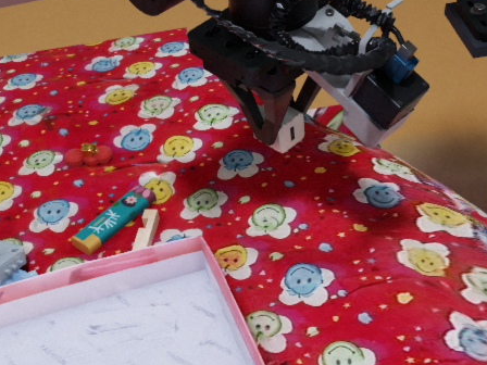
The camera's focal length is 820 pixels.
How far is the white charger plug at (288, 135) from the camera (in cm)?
57.6
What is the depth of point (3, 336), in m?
0.594
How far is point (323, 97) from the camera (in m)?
1.466
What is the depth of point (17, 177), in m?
0.737
